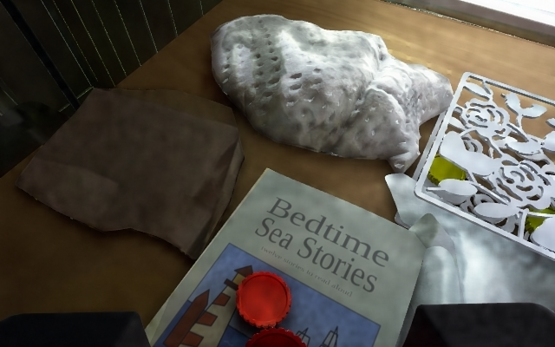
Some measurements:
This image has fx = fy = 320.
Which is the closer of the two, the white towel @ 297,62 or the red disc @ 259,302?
The red disc.
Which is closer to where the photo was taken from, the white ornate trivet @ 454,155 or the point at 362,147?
The white ornate trivet @ 454,155.
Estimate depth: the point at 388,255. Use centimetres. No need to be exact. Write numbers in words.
Twenty-one centimetres.
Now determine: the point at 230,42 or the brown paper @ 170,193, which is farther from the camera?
The point at 230,42.
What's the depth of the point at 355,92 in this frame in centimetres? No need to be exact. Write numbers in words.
Twenty-seven centimetres.
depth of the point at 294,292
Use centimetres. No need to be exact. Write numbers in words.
Twenty centimetres.
